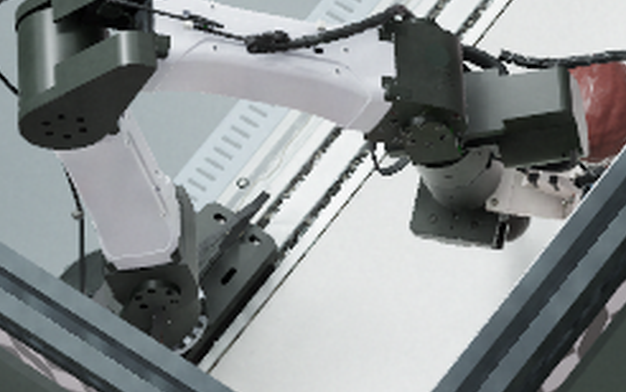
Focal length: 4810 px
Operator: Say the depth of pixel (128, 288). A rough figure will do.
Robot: It's roughly 11 ft from the lens.
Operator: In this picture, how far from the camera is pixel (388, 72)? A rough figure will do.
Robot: Close to 11 ft.
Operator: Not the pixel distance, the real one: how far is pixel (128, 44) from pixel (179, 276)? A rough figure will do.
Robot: Around 1 ft.
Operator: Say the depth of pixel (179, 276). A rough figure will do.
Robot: Looks like 11 ft.
